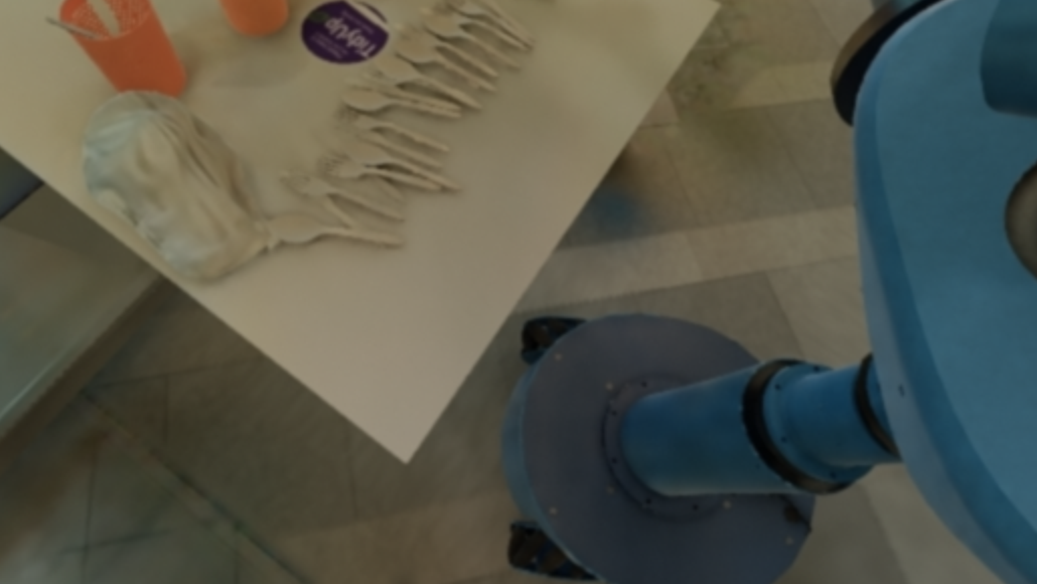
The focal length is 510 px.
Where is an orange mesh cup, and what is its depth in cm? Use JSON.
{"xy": [145, 55], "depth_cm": 55.7}
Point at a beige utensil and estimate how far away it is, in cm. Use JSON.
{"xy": [351, 97], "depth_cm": 64.4}
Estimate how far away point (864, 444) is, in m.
0.503
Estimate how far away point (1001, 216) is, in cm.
22.1
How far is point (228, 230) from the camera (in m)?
0.536
